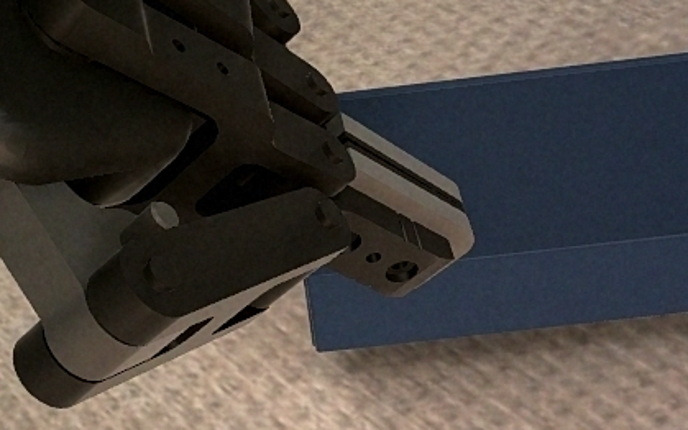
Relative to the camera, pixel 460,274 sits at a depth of 33.1 cm.
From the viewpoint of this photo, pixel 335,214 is 19.6 cm away.
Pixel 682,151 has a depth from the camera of 31.0 cm.
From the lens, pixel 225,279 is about 16.5 cm away.
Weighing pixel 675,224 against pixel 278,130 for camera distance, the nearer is pixel 278,130.
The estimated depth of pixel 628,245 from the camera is 32.9 cm.
